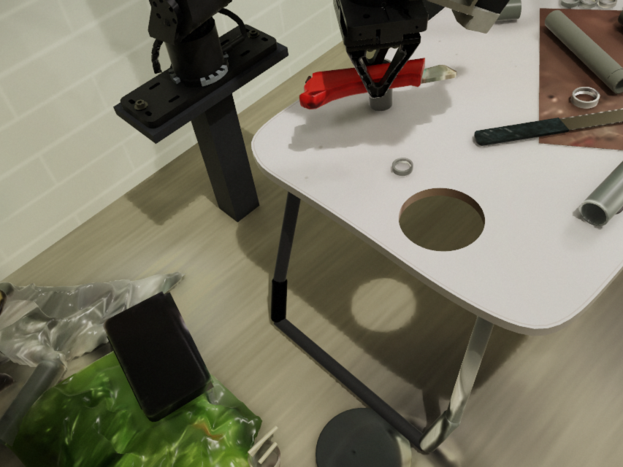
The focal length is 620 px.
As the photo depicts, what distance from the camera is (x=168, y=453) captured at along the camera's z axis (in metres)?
0.66

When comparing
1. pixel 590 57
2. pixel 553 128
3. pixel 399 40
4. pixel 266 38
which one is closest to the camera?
pixel 399 40

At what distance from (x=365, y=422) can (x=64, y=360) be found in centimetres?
38.6

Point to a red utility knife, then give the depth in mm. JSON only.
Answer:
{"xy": [336, 79], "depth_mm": 582}

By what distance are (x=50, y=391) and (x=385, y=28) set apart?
1.853 feet

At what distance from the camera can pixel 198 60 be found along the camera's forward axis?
702 millimetres

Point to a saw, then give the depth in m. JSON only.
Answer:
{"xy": [536, 126], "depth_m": 0.629}

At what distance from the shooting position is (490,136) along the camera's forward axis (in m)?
0.63

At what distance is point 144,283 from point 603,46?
0.64 metres

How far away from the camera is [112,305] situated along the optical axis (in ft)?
2.69

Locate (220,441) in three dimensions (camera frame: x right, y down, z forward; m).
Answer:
(-0.098, 0.225, 0.669)

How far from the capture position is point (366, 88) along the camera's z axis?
0.57m

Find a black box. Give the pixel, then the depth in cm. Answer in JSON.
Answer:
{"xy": [150, 357], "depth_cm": 72.1}

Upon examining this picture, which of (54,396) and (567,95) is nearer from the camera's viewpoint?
(567,95)

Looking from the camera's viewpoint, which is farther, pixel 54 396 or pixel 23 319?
pixel 23 319

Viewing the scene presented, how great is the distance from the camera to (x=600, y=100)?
651mm

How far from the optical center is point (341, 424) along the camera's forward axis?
69.6 centimetres

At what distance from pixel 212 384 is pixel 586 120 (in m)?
0.48

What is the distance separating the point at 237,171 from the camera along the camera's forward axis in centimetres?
85.7

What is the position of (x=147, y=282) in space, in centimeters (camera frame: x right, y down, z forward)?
(-22.5, 6.7, 84.3)
